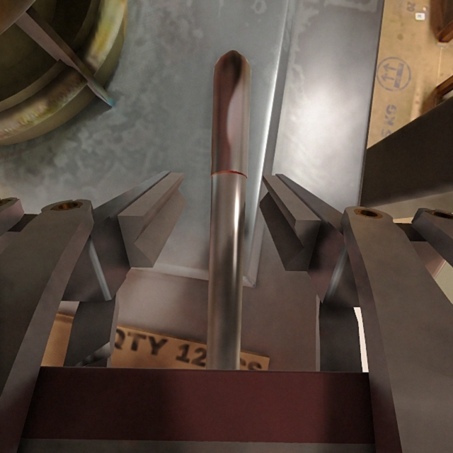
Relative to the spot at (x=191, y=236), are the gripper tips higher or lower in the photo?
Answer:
The gripper tips are higher in the photo.
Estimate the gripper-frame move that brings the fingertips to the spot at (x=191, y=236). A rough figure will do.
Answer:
Left 2 centimeters, down 4 centimeters and forward 1 centimeter.
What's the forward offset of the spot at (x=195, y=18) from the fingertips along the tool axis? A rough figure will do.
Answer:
10 centimeters.
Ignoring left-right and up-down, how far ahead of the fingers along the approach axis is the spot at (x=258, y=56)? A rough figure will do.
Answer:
8 centimeters.
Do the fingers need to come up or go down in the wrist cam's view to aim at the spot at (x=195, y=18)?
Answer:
Up.
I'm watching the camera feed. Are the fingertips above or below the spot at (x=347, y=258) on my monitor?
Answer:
The fingertips appear above the spot at (x=347, y=258) in the camera image.
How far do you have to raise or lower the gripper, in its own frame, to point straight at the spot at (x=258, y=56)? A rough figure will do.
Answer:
Up 8 centimeters.
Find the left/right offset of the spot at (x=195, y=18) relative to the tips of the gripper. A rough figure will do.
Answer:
Left 2 centimeters.
